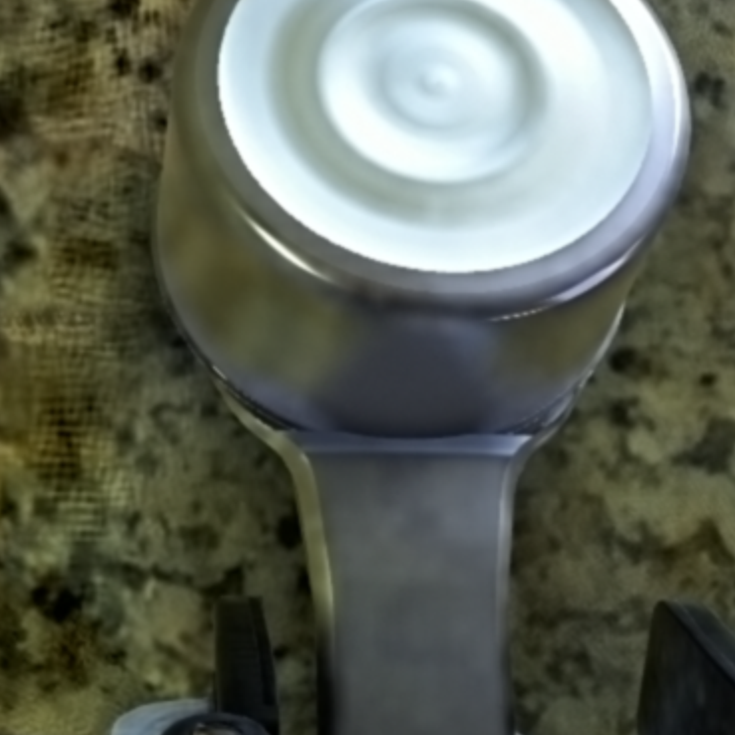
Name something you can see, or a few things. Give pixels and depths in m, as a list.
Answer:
- steel measuring cup [433, 206]: 0.150 m

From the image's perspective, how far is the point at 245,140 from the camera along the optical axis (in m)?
0.15

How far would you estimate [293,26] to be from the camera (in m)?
0.16

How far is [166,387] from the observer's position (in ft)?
0.64

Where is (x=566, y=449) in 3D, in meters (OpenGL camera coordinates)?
(0.033, -0.014, -0.208)

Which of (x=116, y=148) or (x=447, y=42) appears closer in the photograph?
(x=447, y=42)

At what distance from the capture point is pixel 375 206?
149mm

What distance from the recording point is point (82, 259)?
192 millimetres

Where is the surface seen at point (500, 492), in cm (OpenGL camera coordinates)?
(1.8, -1.7, -16.8)

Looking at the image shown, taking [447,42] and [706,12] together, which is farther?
[706,12]

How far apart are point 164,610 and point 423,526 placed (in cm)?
5.1

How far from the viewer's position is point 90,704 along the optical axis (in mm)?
187

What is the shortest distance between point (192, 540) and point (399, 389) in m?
0.05

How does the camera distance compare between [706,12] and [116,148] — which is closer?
[116,148]

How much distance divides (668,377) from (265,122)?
93mm

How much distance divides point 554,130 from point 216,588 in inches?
3.43

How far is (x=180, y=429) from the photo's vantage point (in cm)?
19.4

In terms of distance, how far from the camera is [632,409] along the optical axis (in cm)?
21.1
